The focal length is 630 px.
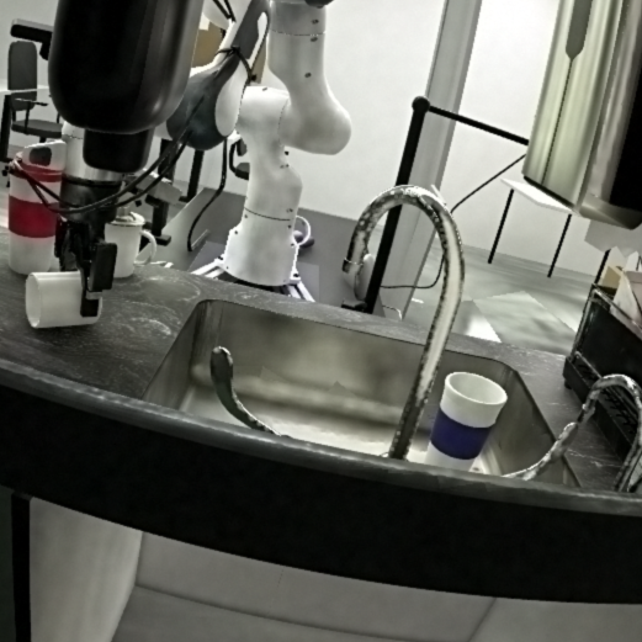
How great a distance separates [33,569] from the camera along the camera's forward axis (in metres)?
0.541

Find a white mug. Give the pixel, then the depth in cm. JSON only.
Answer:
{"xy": [60, 300], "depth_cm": 72.1}

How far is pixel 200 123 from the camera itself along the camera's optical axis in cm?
69.5

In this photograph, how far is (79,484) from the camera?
0.472 m

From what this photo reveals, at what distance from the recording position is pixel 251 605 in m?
1.324

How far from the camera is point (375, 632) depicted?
1.349m

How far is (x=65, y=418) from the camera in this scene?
1.473ft

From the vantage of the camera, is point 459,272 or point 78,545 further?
point 78,545

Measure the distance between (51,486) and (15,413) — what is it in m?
0.070

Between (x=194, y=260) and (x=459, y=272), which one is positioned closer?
(x=459, y=272)

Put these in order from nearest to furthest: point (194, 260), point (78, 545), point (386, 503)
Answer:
point (386, 503)
point (78, 545)
point (194, 260)

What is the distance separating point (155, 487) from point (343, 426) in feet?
1.853

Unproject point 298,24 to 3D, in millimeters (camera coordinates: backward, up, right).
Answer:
(-1032, 525, -31)

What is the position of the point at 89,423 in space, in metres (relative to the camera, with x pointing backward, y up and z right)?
(-0.449, -0.080, -0.172)

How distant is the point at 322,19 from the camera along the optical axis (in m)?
1.051

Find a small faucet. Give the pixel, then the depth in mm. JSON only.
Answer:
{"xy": [630, 385], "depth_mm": 588}

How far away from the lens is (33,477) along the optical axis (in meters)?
0.472

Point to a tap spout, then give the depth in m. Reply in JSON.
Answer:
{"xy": [397, 450], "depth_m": 0.551}

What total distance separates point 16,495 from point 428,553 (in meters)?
0.349

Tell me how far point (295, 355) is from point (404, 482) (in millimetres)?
570
